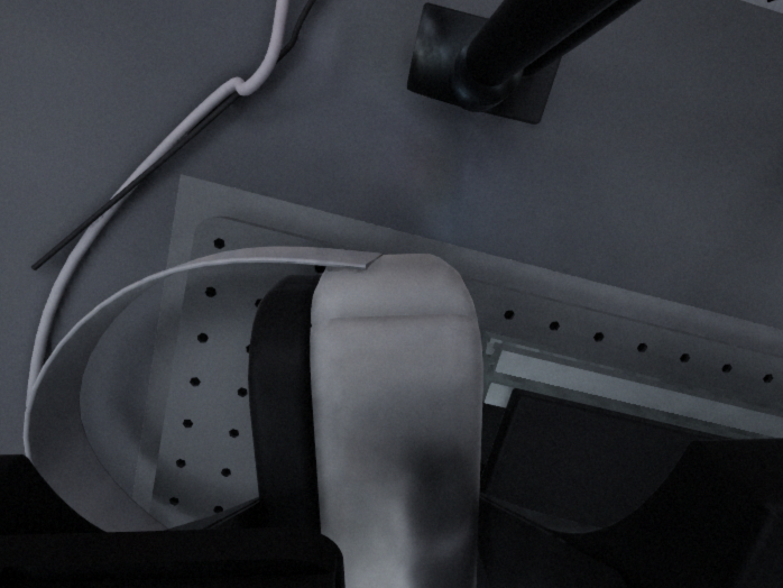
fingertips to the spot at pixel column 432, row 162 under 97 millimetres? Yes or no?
No.
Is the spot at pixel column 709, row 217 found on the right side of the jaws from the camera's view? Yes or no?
Yes.
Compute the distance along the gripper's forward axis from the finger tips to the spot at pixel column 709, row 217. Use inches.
About 4.0 inches.
